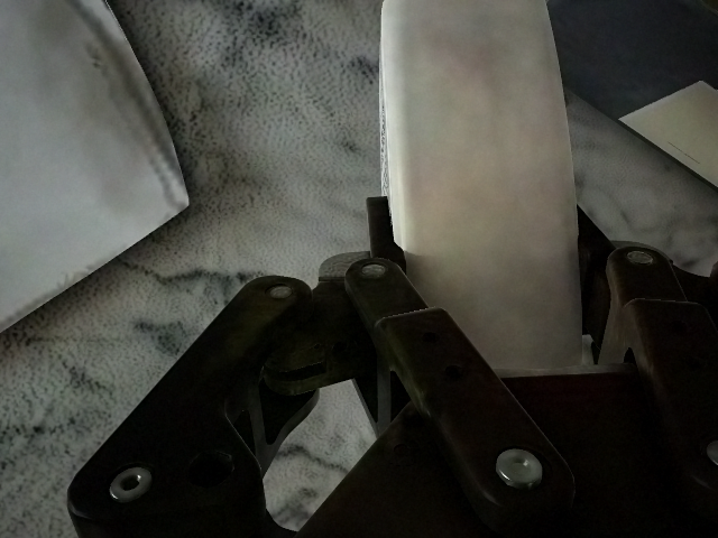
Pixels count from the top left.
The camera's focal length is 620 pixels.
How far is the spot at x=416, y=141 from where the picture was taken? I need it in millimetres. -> roughly 138 mm
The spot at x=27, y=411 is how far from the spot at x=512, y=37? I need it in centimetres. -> roughly 28.9 cm
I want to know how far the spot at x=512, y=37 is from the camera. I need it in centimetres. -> roughly 14.4 cm
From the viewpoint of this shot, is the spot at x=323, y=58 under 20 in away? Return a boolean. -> true
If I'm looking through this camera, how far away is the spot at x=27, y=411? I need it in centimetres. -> roughly 31.1 cm
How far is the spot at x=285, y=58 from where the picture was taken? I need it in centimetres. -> roughly 30.5 cm
